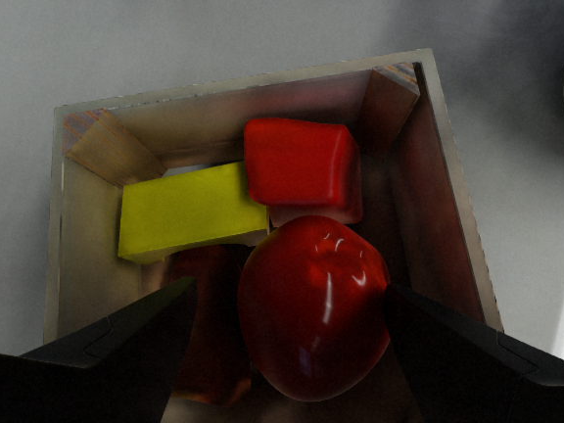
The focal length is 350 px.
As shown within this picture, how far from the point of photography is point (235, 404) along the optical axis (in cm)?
13.8

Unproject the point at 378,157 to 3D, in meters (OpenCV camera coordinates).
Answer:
(0.045, -0.025, 0.165)

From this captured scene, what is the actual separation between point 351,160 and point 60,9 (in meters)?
0.207

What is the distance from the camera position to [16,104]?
19.5cm

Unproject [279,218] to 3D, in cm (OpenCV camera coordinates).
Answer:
(-0.1, 0.3, 14.7)

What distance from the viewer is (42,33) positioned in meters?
0.206

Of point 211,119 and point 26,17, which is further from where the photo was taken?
point 26,17

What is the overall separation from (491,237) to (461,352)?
0.356 feet

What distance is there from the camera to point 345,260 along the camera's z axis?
0.380 feet

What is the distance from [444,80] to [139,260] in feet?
0.569

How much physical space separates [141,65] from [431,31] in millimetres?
160

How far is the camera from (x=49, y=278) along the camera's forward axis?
0.106 m

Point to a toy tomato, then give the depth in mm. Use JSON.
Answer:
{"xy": [314, 307], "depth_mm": 106}

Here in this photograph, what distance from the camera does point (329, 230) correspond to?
119mm

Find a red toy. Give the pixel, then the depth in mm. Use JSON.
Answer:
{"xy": [290, 160], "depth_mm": 130}

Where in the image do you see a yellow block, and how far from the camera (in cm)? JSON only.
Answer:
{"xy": [223, 212], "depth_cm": 13.8}

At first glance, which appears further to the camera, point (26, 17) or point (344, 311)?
point (26, 17)

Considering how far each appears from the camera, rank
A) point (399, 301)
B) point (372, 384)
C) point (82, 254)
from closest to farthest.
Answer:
point (399, 301), point (82, 254), point (372, 384)

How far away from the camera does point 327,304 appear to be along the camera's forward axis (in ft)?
0.349

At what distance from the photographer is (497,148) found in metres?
0.173
